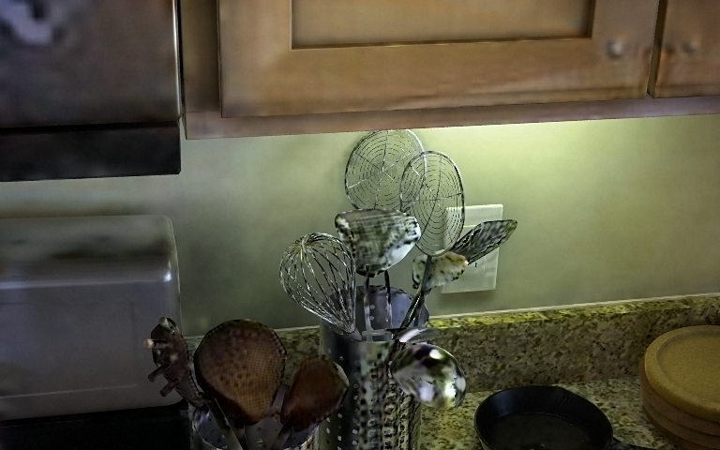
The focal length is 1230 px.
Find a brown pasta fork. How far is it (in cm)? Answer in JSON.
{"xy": [174, 355], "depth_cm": 116.0}
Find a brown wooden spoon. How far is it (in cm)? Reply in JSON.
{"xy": [308, 397], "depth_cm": 118.6}
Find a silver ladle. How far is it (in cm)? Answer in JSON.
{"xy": [439, 375], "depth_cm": 118.4}
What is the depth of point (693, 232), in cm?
151.9
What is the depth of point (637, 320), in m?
1.530
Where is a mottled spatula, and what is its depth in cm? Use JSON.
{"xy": [450, 272], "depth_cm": 132.7}
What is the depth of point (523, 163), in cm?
142.8
